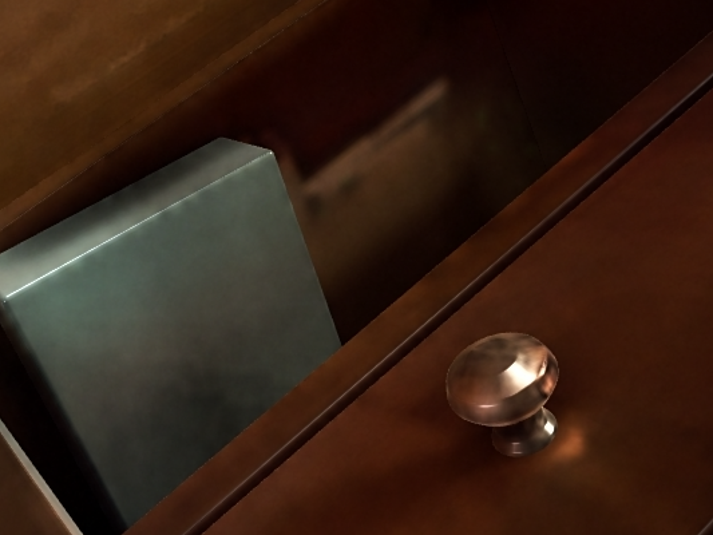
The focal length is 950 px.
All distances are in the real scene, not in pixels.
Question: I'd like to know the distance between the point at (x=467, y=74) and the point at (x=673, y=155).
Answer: 35.7 centimetres

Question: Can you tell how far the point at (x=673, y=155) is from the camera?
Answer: 29.1 centimetres

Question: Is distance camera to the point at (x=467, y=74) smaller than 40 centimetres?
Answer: No

